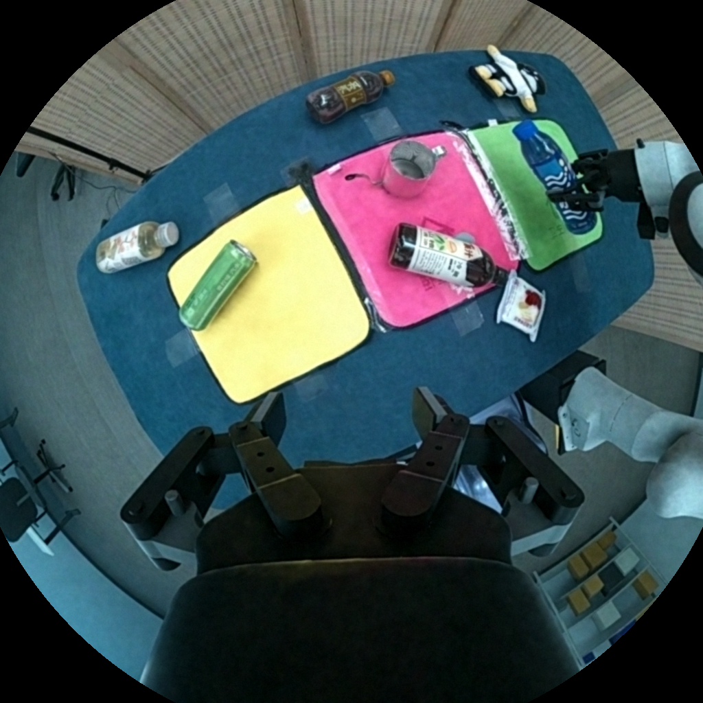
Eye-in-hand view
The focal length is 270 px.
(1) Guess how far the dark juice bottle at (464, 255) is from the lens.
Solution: roughly 338 millimeters
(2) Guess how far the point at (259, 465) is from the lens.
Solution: roughly 73 millimeters
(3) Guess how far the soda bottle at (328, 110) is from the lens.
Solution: roughly 295 millimeters
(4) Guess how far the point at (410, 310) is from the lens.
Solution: roughly 423 millimeters
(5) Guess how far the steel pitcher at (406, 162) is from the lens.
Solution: roughly 360 millimeters
